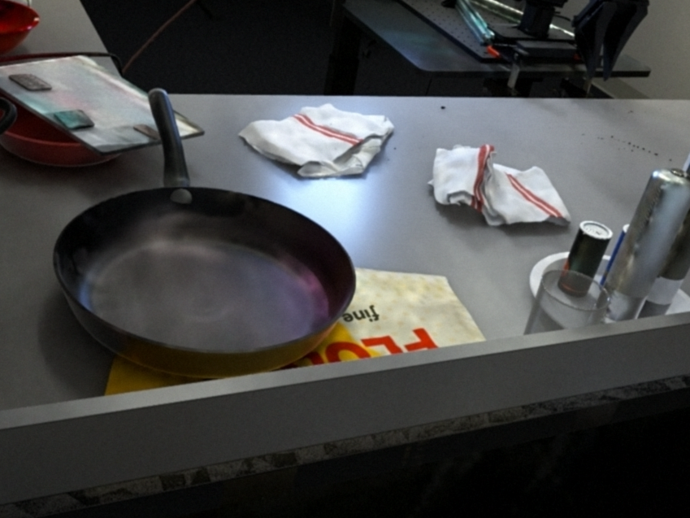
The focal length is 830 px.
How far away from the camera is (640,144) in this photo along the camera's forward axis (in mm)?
1561

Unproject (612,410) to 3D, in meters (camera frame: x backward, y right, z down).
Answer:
(-0.931, 0.303, 0.171)

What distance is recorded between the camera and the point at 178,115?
115.9 centimetres

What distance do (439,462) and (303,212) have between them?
0.376 meters

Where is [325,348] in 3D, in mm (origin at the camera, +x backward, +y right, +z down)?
(-849, -20, 92)

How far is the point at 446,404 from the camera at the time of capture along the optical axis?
0.799 meters

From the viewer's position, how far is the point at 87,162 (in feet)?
3.556

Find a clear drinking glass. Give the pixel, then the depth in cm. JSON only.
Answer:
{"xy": [567, 293], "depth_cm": 87.9}

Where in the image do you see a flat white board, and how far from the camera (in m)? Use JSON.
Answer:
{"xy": [90, 116], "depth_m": 1.104}

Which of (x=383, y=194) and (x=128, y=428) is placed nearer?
(x=128, y=428)

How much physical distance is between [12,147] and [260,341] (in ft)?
1.498

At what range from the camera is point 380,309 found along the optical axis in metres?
0.927

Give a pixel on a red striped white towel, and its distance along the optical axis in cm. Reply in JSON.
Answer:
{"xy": [295, 136], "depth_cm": 126.0}

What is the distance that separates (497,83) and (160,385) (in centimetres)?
115.3

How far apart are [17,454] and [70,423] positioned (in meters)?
0.044

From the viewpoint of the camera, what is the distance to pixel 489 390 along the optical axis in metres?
0.815

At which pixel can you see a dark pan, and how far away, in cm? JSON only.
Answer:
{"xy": [145, 293], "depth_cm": 88.5}

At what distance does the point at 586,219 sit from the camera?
4.098 ft

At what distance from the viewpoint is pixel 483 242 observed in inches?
44.40

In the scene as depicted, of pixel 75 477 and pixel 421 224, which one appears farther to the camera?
pixel 421 224

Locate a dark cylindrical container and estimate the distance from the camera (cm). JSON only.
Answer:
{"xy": [582, 255], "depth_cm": 101.8}
